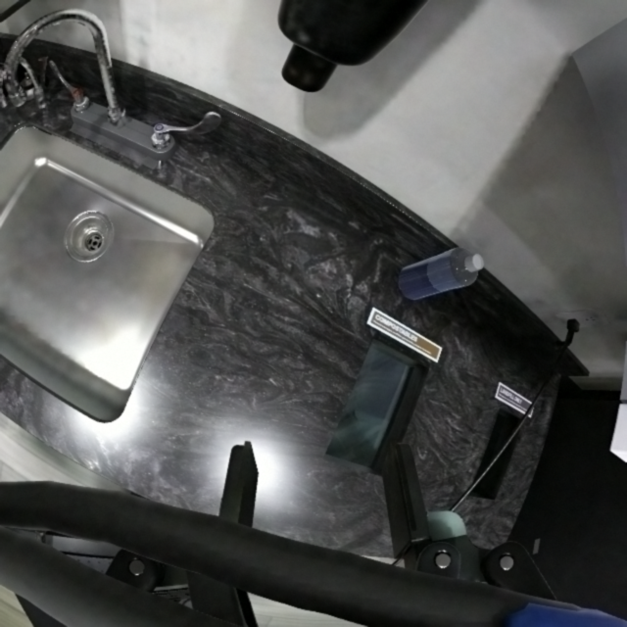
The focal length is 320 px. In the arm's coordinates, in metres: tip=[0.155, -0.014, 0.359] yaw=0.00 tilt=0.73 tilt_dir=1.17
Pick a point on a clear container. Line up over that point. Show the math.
Clear container: at (438, 278)
Going straight down, the gripper lands at: (230, 374)
Gap right in the picture ≈ 0.312 m
Gap up in the picture ≈ 0.153 m
Picture right, in the arm's axes = (cos(yaw), sin(yaw)) = (cos(0.00), sin(0.00)) = (1.000, 0.000)
Picture up, in the arm's axes = (-sin(yaw), cos(yaw)) = (0.000, 1.000)
Move = gap right × picture right + gap up × picture up = 0.312 × (1.000, 0.000) + 0.153 × (0.000, 1.000) = (0.312, 0.153) m
Goal = tip + move = (0.155, -0.014) + (0.312, 0.153) = (0.467, 0.139) m
Length of the move = √(0.312² + 0.153²) = 0.347 m
Lined up already (within 0.02 m)? 0.347 ≥ 0.02, so no
